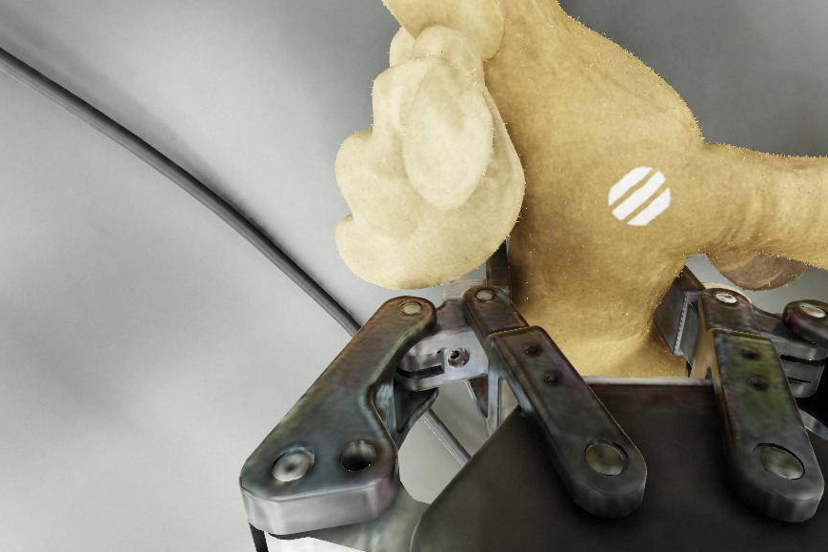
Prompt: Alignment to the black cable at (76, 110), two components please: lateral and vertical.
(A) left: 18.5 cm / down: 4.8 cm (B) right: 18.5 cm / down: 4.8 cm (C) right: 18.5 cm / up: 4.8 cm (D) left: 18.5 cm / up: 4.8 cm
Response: D

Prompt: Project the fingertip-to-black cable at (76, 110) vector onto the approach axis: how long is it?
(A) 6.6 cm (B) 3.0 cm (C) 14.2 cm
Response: B

